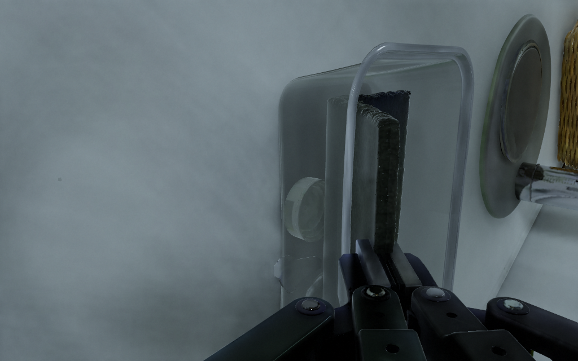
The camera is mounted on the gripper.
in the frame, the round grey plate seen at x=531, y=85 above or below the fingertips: Above.
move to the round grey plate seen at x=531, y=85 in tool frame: Right by 23cm, then up by 5cm, then forward by 34cm.
